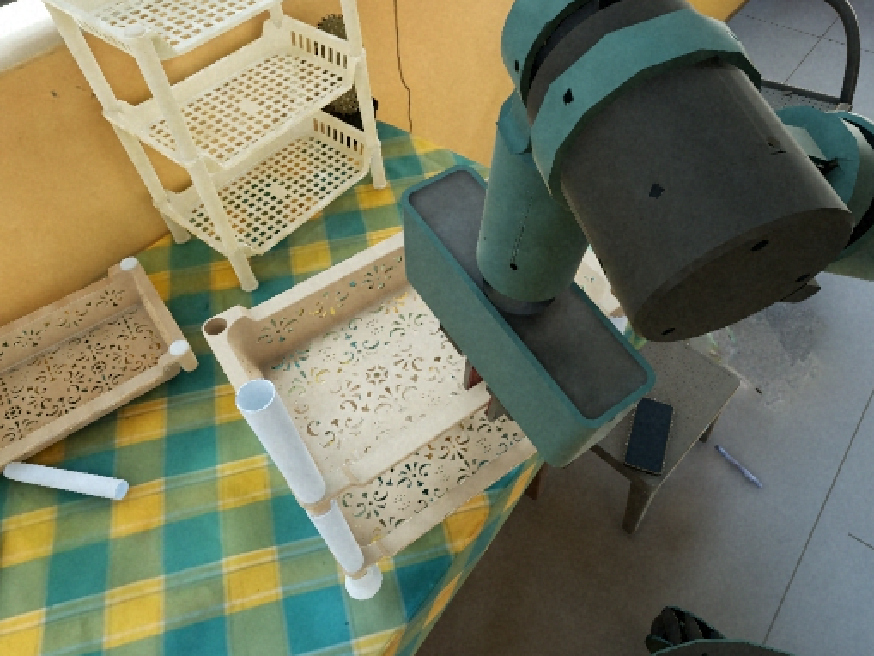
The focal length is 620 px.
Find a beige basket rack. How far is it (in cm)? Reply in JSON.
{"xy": [394, 450], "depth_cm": 39.7}
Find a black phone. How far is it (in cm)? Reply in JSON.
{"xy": [646, 421], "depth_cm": 109.0}
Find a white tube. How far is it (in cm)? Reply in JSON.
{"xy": [272, 435], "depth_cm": 29.8}
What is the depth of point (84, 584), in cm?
54.9
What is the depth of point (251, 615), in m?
0.530
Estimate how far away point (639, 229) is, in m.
0.137
